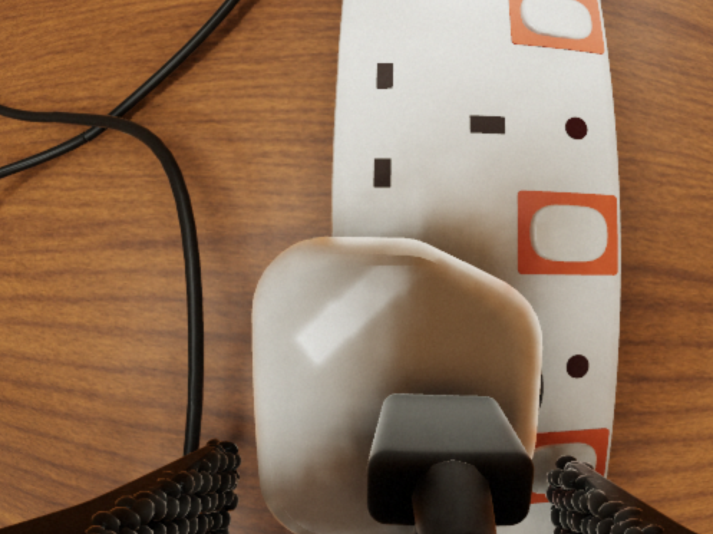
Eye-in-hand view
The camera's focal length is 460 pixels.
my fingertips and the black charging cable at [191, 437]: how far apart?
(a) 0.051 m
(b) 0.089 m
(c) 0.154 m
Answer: (a)
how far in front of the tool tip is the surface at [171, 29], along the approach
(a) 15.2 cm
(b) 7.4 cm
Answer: (b)
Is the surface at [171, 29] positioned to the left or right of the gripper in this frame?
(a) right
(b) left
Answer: (b)
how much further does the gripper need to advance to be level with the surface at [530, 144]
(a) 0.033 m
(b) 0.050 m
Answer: (a)
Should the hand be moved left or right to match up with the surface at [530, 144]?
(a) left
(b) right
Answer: (b)
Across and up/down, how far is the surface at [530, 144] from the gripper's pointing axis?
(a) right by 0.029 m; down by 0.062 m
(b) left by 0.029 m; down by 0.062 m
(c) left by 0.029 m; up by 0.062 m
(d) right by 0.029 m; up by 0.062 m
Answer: (d)
